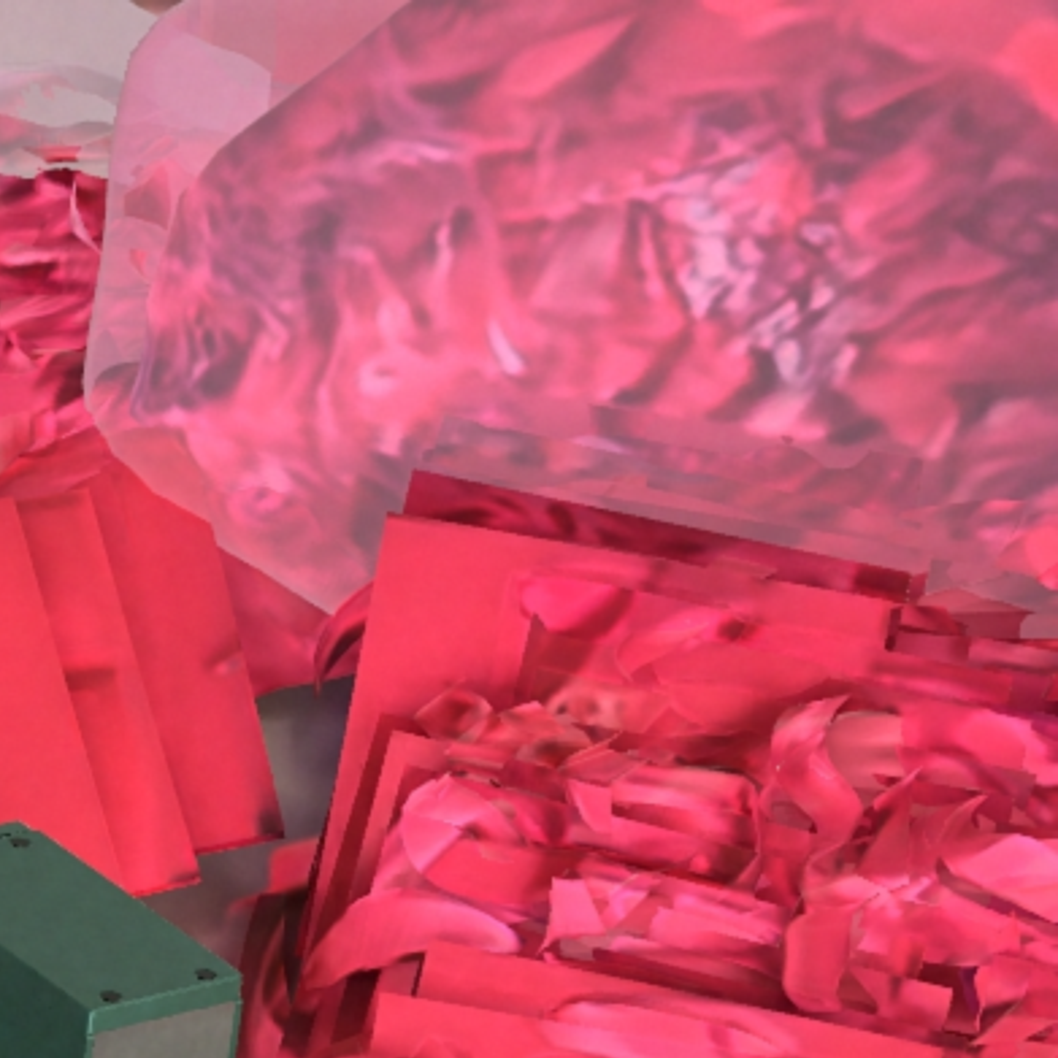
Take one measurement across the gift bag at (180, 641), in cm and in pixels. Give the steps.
Real size: about 3.0 cm
Opposite edges: (135, 657), (235, 622)
Size in the image = sqrt((235 - 135)^2 + (657 - 622)^2) = 106 px
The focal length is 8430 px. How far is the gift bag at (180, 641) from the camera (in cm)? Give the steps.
Distance from the camera = focal length * real size / size in the image = 8430 * 3.0 / 106 = 238.6 cm
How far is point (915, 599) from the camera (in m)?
2.313
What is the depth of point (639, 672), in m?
2.281
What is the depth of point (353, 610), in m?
2.355
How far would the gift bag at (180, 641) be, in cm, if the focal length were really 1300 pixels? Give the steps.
Distance from the camera = focal length * real size / size in the image = 1300 * 3.0 / 106 = 36.8 cm
